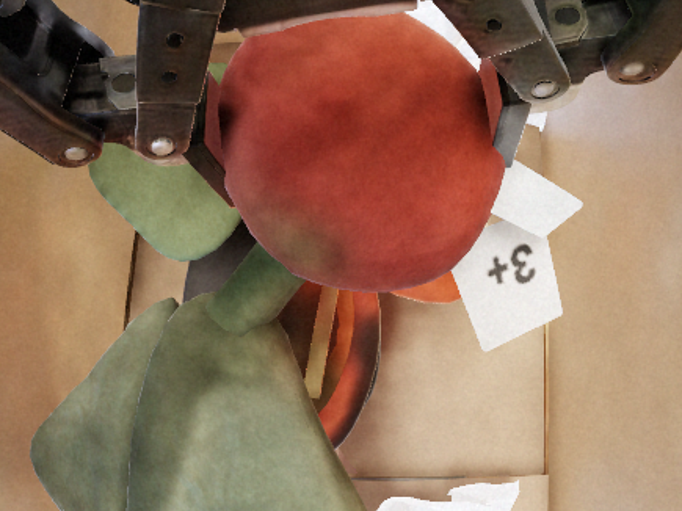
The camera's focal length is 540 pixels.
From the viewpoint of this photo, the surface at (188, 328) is 14.2 cm away.
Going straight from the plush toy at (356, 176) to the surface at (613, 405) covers 11.5 cm.
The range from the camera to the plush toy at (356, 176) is 11.4 cm.
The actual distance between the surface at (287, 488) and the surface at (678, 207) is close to 12.8 cm.
